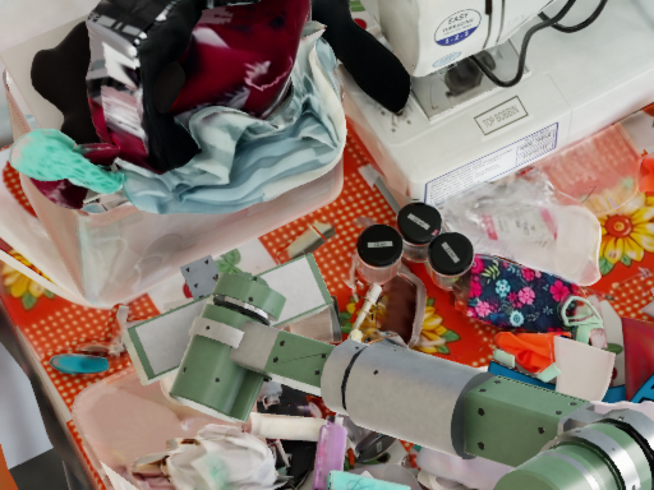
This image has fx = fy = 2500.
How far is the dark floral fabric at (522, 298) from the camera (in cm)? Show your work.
Actual size ≈ 5.8 cm
Endpoints: (513, 328), (532, 269)
Size in pixels = √((532 − 513)² + (328 − 269)²) = 62 px
Distance = focal length × actual size / size in pixels = 2500 × 5.8 / 62 = 233.9 cm
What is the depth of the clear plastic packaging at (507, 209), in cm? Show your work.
Actual size ≈ 13.9 cm
Endpoints: (454, 192), (601, 239)
Size in pixels = √((601 − 454)² + (239 − 192)²) = 154 px
Distance = focal length × actual size / size in pixels = 2500 × 13.9 / 154 = 225.6 cm
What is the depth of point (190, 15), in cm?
207.0
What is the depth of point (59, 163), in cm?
206.4
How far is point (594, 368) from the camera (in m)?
2.188
